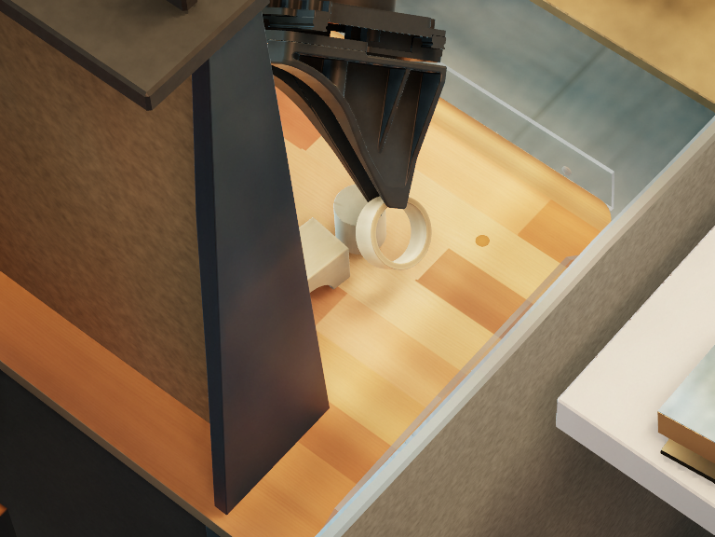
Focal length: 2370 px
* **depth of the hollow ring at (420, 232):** 1.30 metres
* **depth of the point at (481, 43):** 2.11 metres
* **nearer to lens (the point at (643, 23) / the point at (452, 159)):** the point at (452, 159)
